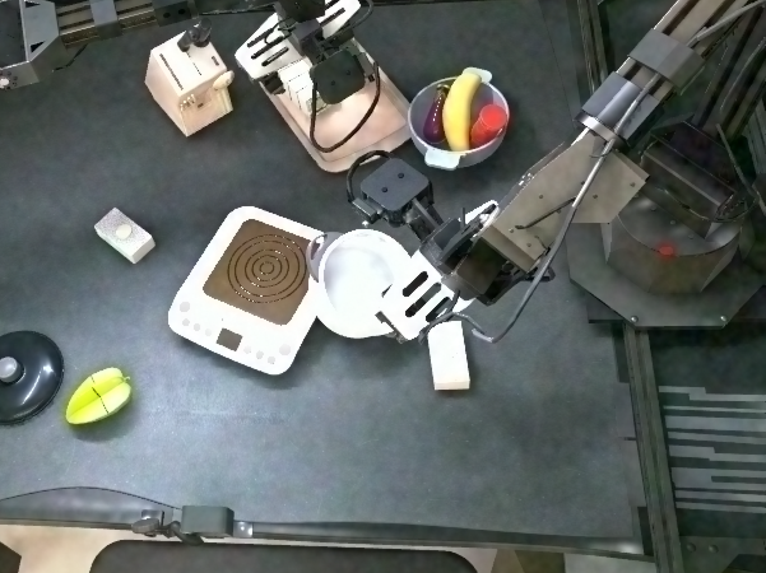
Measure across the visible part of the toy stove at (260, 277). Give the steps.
Real span ≈ 17.9 cm
Edge pixels: (221, 355), (289, 220)
Span in the image = √((289 − 221)² + (355 − 220)²) = 151 px
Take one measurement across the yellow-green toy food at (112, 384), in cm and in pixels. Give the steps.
Real span ≈ 4.4 cm
Edge pixels: (104, 370), (125, 404)
Span in the image = √((125 − 104)² + (404 − 370)²) = 40 px
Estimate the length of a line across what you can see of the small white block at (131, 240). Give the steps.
Real span ≈ 7.3 cm
Edge pixels: (102, 217), (147, 253)
Span in the image = √((147 − 102)² + (253 − 217)²) = 58 px
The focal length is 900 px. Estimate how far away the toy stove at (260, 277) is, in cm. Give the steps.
Depth = focal length × real span ÷ span in the image = 900 × 17.9 ÷ 151 = 106.7 cm
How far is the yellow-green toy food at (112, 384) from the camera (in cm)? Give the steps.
Depth = focal length × real span ÷ span in the image = 900 × 4.4 ÷ 40 = 99.0 cm
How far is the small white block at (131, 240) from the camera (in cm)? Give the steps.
Depth = focal length × real span ÷ span in the image = 900 × 7.3 ÷ 58 = 113.3 cm
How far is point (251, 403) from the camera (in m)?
0.98
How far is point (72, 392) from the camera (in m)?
1.01
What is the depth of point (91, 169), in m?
1.18
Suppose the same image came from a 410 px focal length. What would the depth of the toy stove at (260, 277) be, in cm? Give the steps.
Depth = focal length × real span ÷ span in the image = 410 × 17.9 ÷ 151 = 48.6 cm
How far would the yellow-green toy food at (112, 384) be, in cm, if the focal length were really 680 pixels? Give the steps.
Depth = focal length × real span ÷ span in the image = 680 × 4.4 ÷ 40 = 74.8 cm
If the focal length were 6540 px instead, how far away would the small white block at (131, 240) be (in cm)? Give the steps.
Depth = focal length × real span ÷ span in the image = 6540 × 7.3 ÷ 58 = 823.1 cm
